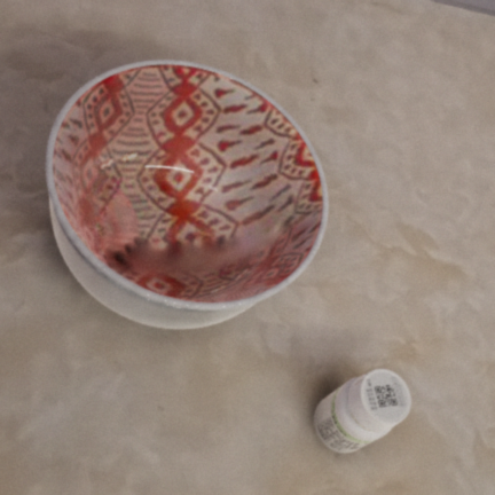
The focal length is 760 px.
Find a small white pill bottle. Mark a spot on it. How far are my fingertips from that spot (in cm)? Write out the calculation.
Where the fingertips would meet: pixel (273, 420), depth ~ 8.8 cm
Small white pill bottle: pixel (330, 416), depth ~ 35.3 cm
Forward = object depth - fingertip depth = 35.3 - 8.8 = 26.5 cm
Right of the fingertips ~ 2.9 cm
Down from the fingertips ~ 5.8 cm
Total distance = sqrt(forward**2 + right**2 + down**2) = sqrt(26.5**2 + 2.9**2 + 5.8**2) = 27.3 cm
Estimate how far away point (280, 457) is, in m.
0.358
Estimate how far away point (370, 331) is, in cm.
40.6
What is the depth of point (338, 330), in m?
0.400
